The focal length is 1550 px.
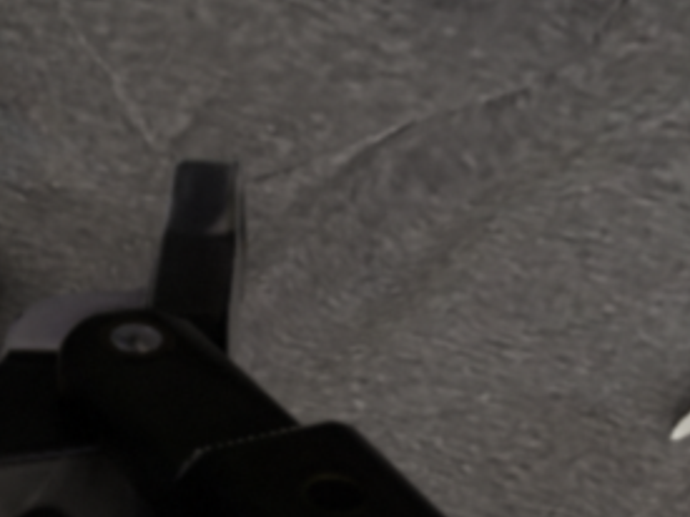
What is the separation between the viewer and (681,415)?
0.409 metres

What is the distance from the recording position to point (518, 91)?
0.350 meters

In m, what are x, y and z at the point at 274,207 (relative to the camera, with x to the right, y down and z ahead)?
(-0.017, -0.013, 0.381)

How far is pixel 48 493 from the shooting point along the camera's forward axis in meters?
0.115

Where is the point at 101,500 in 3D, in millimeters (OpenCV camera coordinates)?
(-19, 19, 118)

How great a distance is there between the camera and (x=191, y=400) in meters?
0.111

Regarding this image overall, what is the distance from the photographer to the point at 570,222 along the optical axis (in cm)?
37.4

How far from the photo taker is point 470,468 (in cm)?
43.9

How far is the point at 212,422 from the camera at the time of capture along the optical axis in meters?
0.108

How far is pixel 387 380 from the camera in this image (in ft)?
1.381

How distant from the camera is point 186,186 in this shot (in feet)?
0.499
